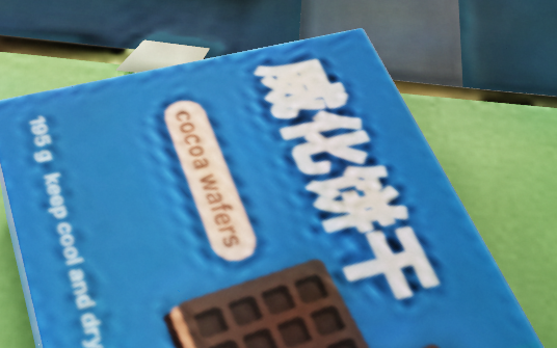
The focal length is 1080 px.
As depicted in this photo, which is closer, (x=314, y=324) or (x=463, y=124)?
(x=314, y=324)

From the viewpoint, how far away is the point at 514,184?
30.3cm

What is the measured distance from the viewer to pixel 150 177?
0.236 metres

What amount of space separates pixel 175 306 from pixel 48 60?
12.7 centimetres

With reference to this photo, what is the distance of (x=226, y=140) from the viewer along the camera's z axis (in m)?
0.245

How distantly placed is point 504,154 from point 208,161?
0.106 m

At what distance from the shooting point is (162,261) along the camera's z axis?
0.223 m

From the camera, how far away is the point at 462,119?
0.317 metres

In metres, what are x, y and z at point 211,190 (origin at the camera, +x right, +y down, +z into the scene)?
(-0.015, 0.004, 0.236)

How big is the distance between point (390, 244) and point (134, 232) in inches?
2.13

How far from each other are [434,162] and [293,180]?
0.109ft

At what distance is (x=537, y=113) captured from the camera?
1.055 ft

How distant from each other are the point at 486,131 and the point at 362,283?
0.350ft

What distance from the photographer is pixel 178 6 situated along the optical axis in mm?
341

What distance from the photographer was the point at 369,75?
0.262 meters

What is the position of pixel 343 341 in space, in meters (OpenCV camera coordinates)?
(0.013, 0.033, 0.215)

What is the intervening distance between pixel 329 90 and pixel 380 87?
0.013 m

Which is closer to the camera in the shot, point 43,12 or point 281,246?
point 281,246

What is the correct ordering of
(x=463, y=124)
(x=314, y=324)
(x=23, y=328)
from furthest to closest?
(x=463, y=124) > (x=23, y=328) > (x=314, y=324)

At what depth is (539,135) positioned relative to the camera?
316mm

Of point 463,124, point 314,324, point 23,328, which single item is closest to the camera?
point 314,324

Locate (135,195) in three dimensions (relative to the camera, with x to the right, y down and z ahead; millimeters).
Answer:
(-31, 5, 233)
